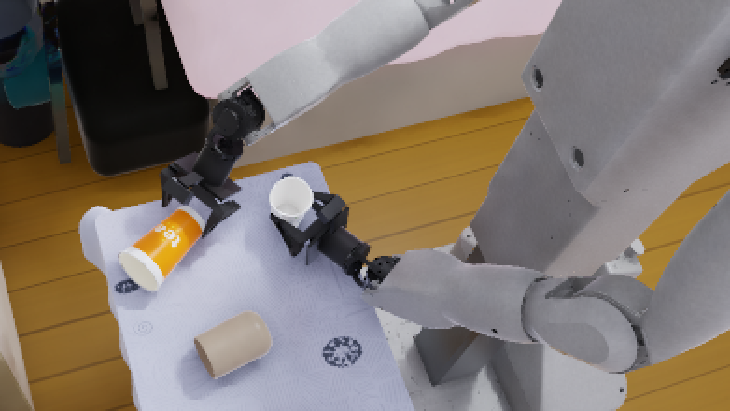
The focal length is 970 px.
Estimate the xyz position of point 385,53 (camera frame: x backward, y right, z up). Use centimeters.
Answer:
(-147.8, 3.0, 22.9)

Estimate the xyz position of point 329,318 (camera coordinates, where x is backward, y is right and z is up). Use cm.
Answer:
(-162.9, -6.0, -18.9)

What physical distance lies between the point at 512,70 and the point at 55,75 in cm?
121.3

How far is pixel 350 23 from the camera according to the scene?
4.810ft

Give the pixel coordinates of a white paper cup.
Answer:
[286, 193]

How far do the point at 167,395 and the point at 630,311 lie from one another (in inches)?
28.64

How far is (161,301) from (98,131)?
85.4 cm

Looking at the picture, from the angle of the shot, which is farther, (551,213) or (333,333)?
(333,333)

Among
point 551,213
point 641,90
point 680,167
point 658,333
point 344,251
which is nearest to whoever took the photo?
point 641,90

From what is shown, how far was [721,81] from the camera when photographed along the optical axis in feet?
3.473

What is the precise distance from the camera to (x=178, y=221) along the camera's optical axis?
1.591 meters

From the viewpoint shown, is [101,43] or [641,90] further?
[101,43]

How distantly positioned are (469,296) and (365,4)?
1.515ft

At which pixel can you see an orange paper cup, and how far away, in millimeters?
(161, 241), 1559 millimeters

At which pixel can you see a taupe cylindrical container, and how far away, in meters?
(243, 340), 1.508 meters

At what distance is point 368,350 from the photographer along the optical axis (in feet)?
5.300

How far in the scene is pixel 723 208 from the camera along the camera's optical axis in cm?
106.4

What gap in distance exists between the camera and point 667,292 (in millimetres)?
1142

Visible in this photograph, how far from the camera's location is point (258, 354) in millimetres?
1527

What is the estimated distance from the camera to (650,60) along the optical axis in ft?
3.364
